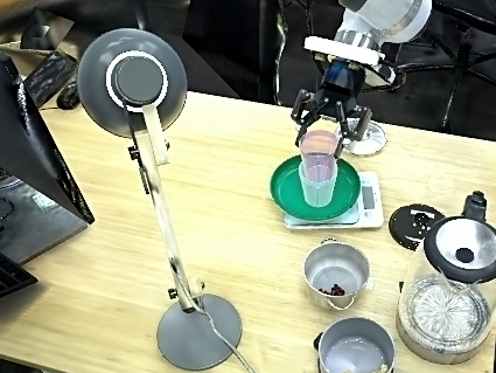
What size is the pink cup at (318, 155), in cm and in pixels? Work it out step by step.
True span ≈ 9.7 cm
Edge pixels: (318, 130), (318, 182)
Span in pixels = 182 - 130 = 52 px
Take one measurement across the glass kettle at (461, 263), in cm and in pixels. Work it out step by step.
True span ≈ 28.5 cm
Edge pixels: (429, 361), (484, 196)
Span in pixels = sqrt((484 - 429)^2 + (361 - 196)^2) = 174 px
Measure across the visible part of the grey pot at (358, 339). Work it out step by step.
True span ≈ 12.6 cm
Edge pixels: (317, 364), (395, 354)
Span in pixels = sqrt((395 - 317)^2 + (364 - 354)^2) = 79 px
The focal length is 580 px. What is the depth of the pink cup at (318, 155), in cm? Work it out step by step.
Depth = focal length * true span / span in pixels = 580 * 9.7 / 52 = 108.2 cm
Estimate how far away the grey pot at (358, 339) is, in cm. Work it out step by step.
Depth = focal length * true span / span in pixels = 580 * 12.6 / 79 = 92.5 cm
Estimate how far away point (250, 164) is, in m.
1.279
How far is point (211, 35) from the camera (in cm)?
175.7
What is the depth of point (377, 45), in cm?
105.2
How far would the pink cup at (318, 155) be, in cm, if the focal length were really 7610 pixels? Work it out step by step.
Depth = focal length * true span / span in pixels = 7610 * 9.7 / 52 = 1419.6 cm
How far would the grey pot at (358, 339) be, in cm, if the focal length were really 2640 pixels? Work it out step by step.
Depth = focal length * true span / span in pixels = 2640 * 12.6 / 79 = 421.1 cm
